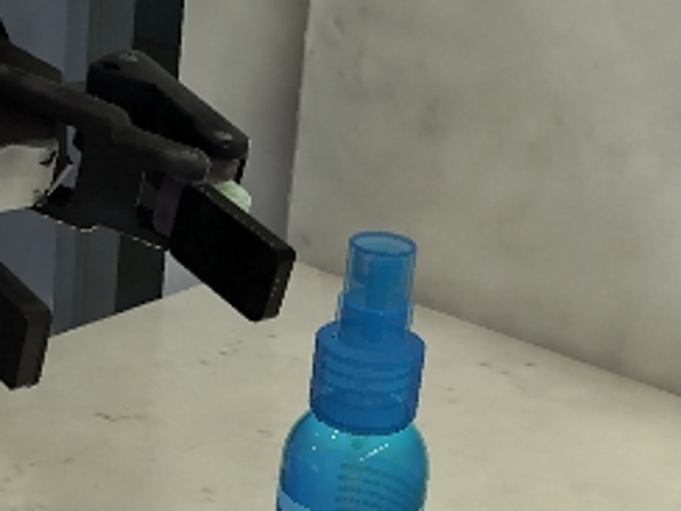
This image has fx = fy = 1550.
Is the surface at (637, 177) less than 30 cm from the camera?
No.

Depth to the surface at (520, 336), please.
~60.6 cm.

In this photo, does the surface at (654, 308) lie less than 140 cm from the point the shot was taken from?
Yes.

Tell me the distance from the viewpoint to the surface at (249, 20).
~67.3 cm.

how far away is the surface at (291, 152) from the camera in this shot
~67.5 cm.

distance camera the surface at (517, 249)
~59.8 cm.

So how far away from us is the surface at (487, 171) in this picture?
~59.9 cm.

